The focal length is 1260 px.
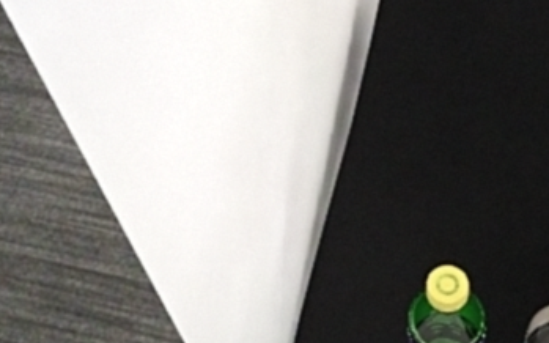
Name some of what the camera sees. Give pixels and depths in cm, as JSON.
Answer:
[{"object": "green soda bottle", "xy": [449, 321], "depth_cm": 95.1}]

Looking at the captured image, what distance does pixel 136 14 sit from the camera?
0.595m

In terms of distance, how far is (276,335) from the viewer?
3.659ft

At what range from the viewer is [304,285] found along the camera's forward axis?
124.6cm

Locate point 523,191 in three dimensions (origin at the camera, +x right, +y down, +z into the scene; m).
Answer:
(0.239, 0.019, 1.215)

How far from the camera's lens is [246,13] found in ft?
2.727

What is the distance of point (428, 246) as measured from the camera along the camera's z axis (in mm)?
1201

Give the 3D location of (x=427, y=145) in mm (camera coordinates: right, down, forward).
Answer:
(151, -26, 1247)

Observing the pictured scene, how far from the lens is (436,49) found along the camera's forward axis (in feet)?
4.242

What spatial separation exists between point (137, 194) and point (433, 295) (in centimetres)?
34.9

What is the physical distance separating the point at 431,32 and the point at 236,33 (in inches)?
20.82

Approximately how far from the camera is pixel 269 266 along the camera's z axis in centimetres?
104.0

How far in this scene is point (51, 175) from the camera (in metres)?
2.133
